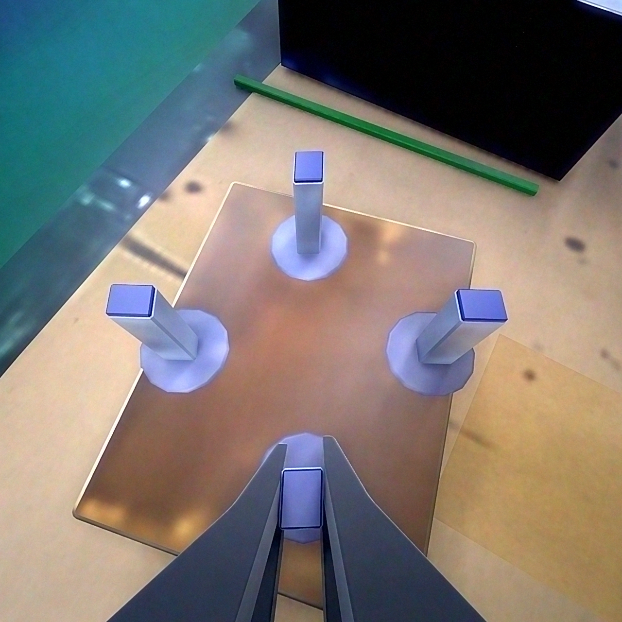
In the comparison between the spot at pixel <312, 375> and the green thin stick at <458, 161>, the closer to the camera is the spot at pixel <312, 375>.
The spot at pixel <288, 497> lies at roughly eight centimetres from the camera.
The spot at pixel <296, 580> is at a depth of twelve centimetres.
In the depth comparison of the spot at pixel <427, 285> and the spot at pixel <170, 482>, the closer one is the spot at pixel <170, 482>.
